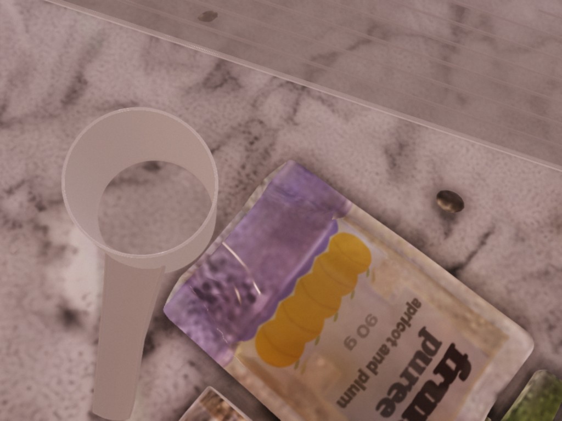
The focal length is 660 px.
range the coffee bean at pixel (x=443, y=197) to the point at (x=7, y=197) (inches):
6
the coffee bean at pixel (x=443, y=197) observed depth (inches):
10
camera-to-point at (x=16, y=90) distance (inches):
10
